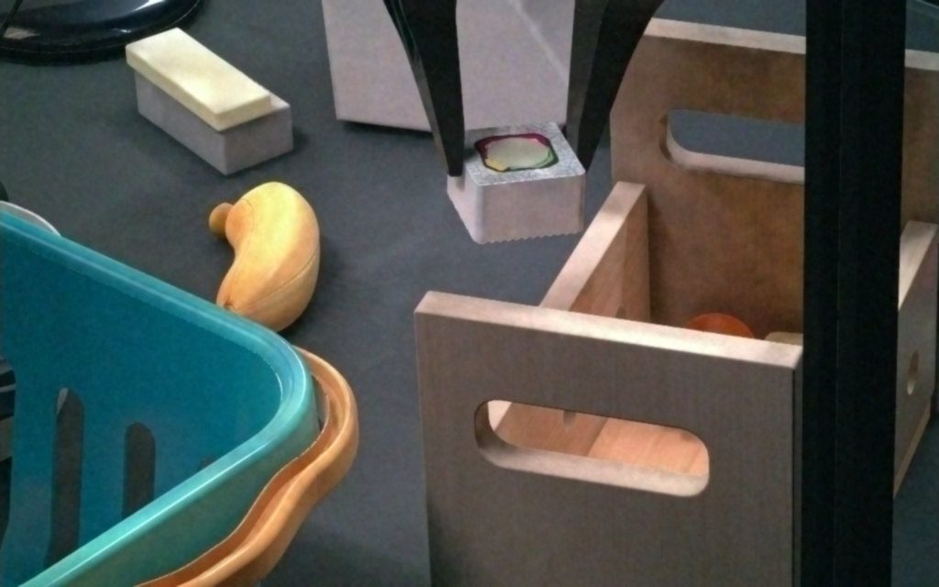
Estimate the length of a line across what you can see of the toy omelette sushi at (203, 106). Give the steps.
Physical size ~ 3.9 cm
Edge pixels: (179, 142), (232, 66)
Size in pixels = sqrt((232 - 179)**2 + (142 - 66)**2) = 93 px
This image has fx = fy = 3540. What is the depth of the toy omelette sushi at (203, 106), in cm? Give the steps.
Distance from the camera = focal length * physical size / size in pixels = 3540 * 3.9 / 93 = 148.5 cm
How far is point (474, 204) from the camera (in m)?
1.11
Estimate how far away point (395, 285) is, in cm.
134.2
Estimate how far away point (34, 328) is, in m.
1.14
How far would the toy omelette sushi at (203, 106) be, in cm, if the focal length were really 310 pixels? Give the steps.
Distance from the camera = focal length * physical size / size in pixels = 310 * 3.9 / 93 = 13.0 cm
